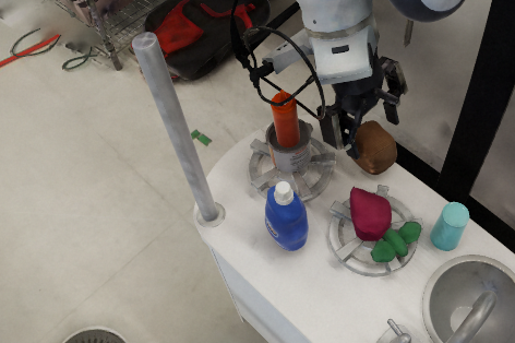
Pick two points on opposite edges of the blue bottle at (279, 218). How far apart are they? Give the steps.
Real span ≈ 5.8 cm
Opposite edges: (264, 218), (307, 218)
Apparent span = 307 - 264 = 43 px
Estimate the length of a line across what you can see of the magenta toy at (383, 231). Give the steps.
Real span ≈ 10.4 cm
Opposite edges: (349, 206), (409, 251)
Apparent span = sqrt((409 - 349)^2 + (251 - 206)^2) = 75 px
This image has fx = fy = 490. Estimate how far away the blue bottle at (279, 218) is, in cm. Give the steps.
Distance = focal length * real span / apparent span = 490 * 5.8 / 43 = 66.1 cm
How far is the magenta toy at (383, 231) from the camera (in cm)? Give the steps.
Distance = focal length * real span / apparent span = 490 * 10.4 / 75 = 67.9 cm
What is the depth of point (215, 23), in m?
1.470
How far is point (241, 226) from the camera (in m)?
0.735
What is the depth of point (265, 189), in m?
0.747
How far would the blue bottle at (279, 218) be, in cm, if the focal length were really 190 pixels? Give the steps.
Distance = focal length * real span / apparent span = 190 * 5.8 / 43 = 25.6 cm
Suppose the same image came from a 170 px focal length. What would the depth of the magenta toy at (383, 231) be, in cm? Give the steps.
Distance = focal length * real span / apparent span = 170 * 10.4 / 75 = 23.6 cm
